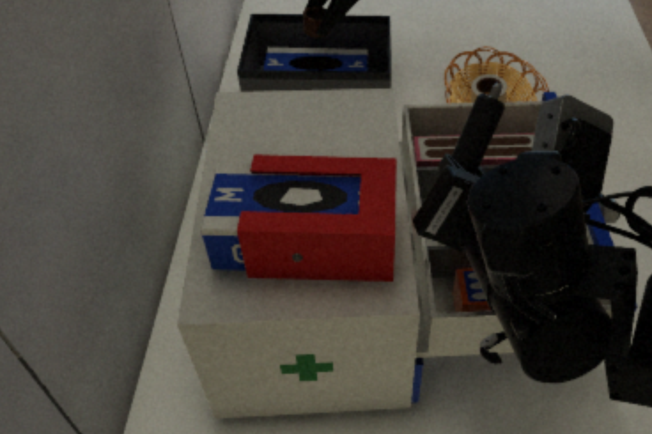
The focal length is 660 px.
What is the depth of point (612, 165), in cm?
78.0
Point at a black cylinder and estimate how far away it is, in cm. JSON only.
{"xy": [468, 140], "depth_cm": 51.1}
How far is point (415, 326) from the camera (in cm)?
46.9
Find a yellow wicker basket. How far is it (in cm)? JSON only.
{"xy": [457, 78], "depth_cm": 82.7}
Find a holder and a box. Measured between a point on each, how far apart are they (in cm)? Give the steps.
Holder: pixel (371, 259), depth ≈ 45.6 cm
Box: pixel (337, 190), depth ≈ 46.8 cm
Gap across the image ≈ 5.5 cm
Depth gap = 46.8 - 45.6 = 1.2 cm
Distance = √(gap across the image² + depth gap²) = √(5.5² + 1.2²) = 5.6 cm
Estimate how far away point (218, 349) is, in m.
0.474
